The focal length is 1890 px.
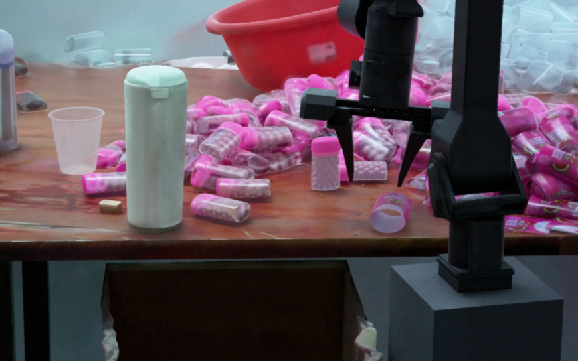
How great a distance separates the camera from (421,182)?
7.525ft

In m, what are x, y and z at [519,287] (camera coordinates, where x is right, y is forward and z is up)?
(0.239, 1.960, -0.111)

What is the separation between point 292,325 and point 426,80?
43.0cm

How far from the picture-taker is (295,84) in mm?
2461

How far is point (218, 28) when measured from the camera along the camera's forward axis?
105.15 inches

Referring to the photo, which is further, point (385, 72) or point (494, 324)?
point (385, 72)

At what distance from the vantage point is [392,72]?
211.8 cm

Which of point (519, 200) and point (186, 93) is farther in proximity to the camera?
point (186, 93)

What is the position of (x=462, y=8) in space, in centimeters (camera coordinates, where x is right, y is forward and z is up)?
(17.4, 190.0, 17.3)

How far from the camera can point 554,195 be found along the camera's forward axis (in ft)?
7.189

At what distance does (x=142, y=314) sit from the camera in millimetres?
2298

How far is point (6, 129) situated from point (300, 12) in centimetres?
63.1

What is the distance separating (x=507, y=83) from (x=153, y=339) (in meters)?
0.762

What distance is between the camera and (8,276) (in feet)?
7.531

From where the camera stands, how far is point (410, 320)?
1966 mm

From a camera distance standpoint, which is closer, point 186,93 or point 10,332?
point 186,93

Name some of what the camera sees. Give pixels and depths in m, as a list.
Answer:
- pink cylinder (402, 202): 2.150 m
- bare tube (234, 187): 2.229 m
- white thermos bottle (164, 95): 2.064 m
- clear candy tube (326, 163): 2.269 m
- translucent plastic cup (84, 129): 2.313 m

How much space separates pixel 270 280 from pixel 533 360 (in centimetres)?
45.4
